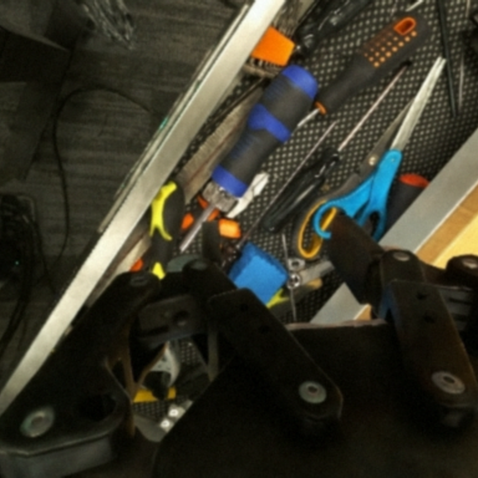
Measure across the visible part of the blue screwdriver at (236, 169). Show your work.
Actual size ~ 17.9 cm
Edges: (180, 249), (307, 71)
Size in pixels = sqrt((307 - 180)**2 + (249 - 71)**2) = 219 px
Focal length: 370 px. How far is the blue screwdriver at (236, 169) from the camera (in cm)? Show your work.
Distance from the camera = focal length * actual size / size in pixels = 370 * 17.9 / 219 = 30.2 cm
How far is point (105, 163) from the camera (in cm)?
104.0
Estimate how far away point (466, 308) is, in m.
0.114
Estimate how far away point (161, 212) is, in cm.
29.5
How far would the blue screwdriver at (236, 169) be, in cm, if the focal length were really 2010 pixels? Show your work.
Distance from the camera = focal length * actual size / size in pixels = 2010 * 17.9 / 219 = 164.3 cm
